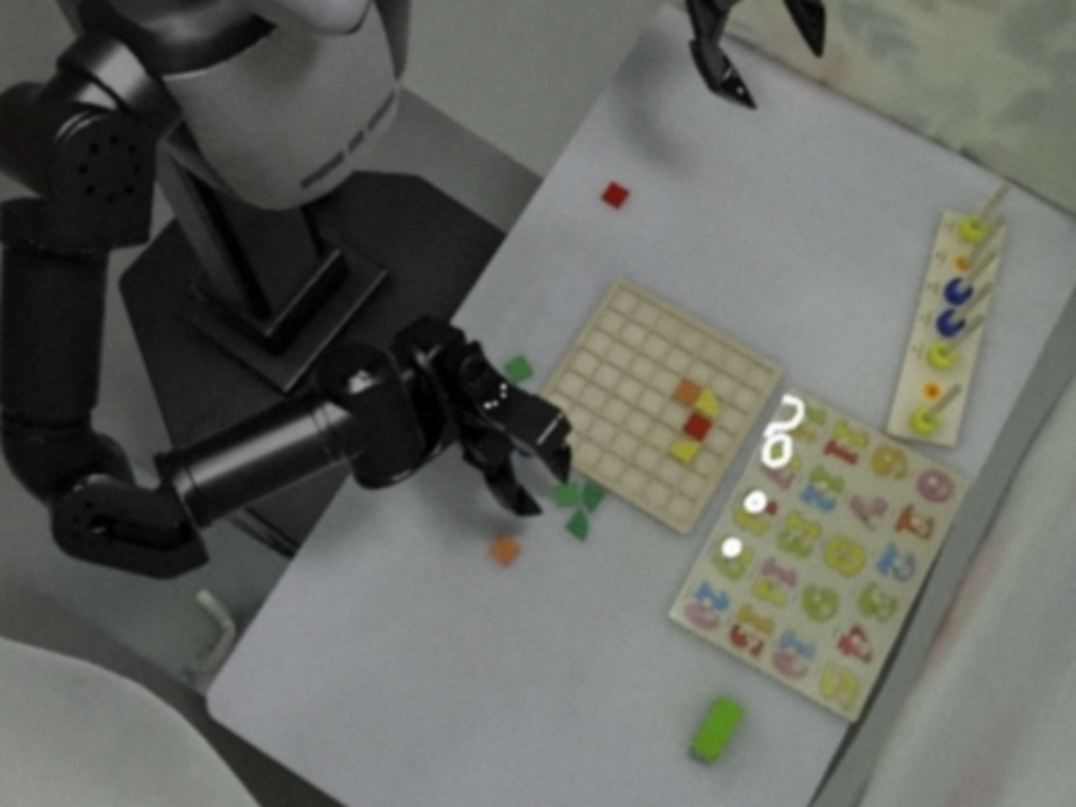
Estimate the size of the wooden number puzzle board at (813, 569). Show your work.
True span ≈ 30.3 cm
Edge pixels: (760, 671), (884, 435)
Apparent span = √((884 − 760)² + (671 − 435)²) = 267 px
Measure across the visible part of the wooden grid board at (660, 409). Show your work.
True span ≈ 22.4 cm
Edge pixels: (567, 354), (735, 453)
Apparent span = √((735 − 567)² + (453 − 354)²) = 195 px
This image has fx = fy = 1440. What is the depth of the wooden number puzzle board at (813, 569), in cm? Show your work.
Depth = focal length × true span ÷ apparent span = 1440 × 30.3 ÷ 267 = 163.4 cm
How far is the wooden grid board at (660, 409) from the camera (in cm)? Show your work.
Depth = focal length × true span ÷ apparent span = 1440 × 22.4 ÷ 195 = 165.4 cm
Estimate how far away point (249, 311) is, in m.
2.05
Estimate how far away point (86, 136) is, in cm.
108.6
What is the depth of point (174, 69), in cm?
113.4
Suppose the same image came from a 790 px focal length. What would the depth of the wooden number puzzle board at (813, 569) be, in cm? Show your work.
Depth = focal length × true span ÷ apparent span = 790 × 30.3 ÷ 267 = 89.7 cm
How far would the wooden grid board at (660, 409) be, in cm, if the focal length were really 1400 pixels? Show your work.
Depth = focal length × true span ÷ apparent span = 1400 × 22.4 ÷ 195 = 160.8 cm
